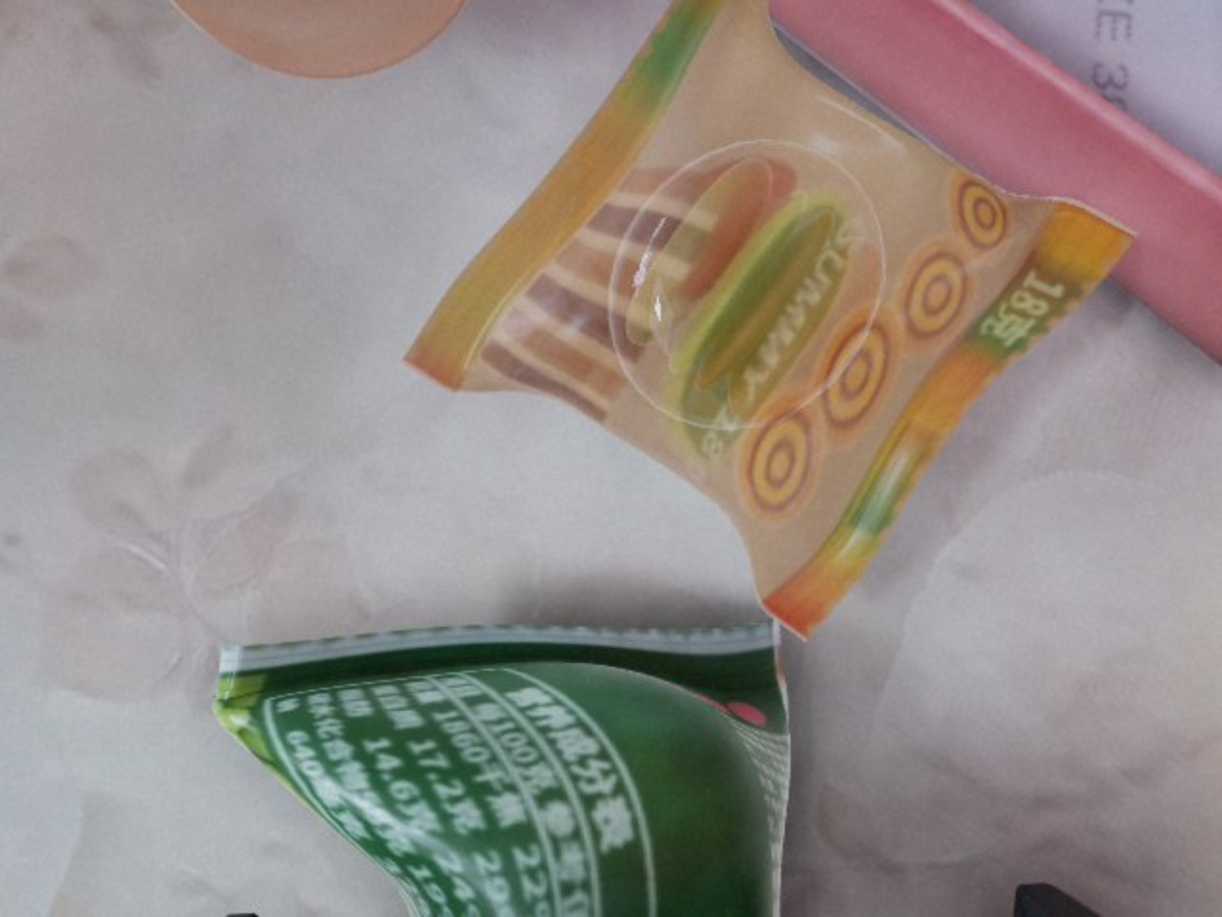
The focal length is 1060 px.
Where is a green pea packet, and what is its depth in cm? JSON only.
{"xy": [466, 805], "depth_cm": 8.5}
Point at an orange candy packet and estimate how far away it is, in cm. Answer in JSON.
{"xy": [795, 350], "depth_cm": 9.9}
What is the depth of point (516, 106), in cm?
12.2
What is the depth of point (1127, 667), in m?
0.12
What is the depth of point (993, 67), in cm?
9.2
